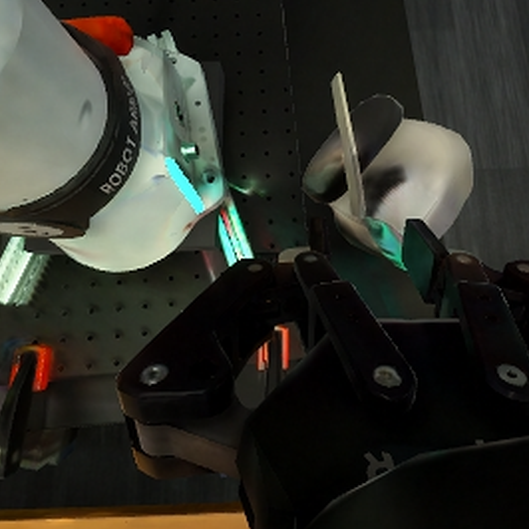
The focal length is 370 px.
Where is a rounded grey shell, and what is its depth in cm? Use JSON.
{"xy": [374, 183], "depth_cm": 25.9}
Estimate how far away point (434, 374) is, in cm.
8.2
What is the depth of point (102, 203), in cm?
23.1
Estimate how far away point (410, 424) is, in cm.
7.0
